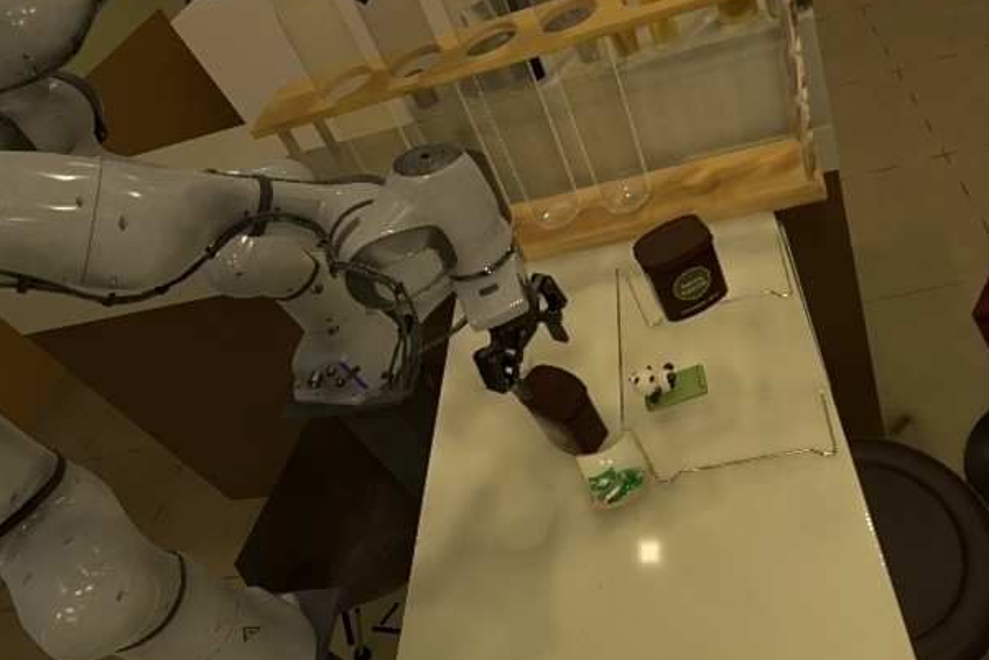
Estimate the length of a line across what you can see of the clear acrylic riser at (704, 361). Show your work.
Physical size ≈ 24.5 cm
Endpoints: (620, 381), (816, 336)
Size in the image = √((816 - 620)² + (381 - 336)²) = 201 px
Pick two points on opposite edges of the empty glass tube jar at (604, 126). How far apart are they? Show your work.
Physical size ≈ 9.2 cm
Endpoints: (577, 136), (630, 118)
Size in the image = √((630 - 577)² + (136 - 118)²) = 56 px
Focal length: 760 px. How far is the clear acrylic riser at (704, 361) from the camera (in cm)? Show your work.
Depth = focal length · physical size / size in the image = 760 · 24.5 / 201 = 92.6 cm
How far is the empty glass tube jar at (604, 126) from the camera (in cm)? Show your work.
Depth = focal length · physical size / size in the image = 760 · 9.2 / 56 = 124.9 cm
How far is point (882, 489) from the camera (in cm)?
123.4
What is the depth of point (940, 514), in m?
1.177
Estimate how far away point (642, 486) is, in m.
0.958
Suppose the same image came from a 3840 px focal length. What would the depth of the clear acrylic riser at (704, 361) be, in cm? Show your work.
Depth = focal length · physical size / size in the image = 3840 · 24.5 / 201 = 468.1 cm
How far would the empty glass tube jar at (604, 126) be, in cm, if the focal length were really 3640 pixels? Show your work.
Depth = focal length · physical size / size in the image = 3640 · 9.2 / 56 = 598.0 cm
